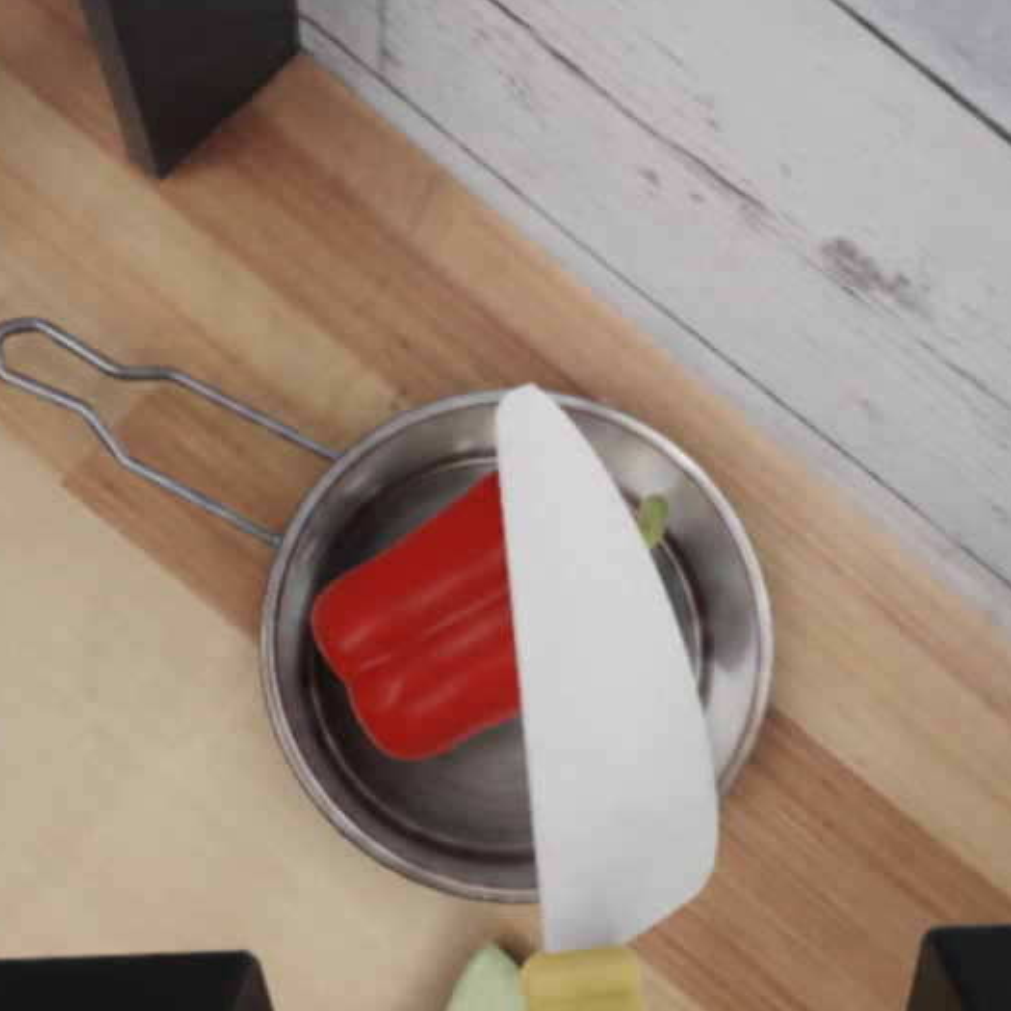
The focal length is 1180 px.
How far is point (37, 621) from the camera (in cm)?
23.7
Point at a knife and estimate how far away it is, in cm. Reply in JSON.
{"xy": [596, 863], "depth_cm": 15.6}
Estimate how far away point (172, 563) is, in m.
0.244
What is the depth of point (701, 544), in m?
0.251
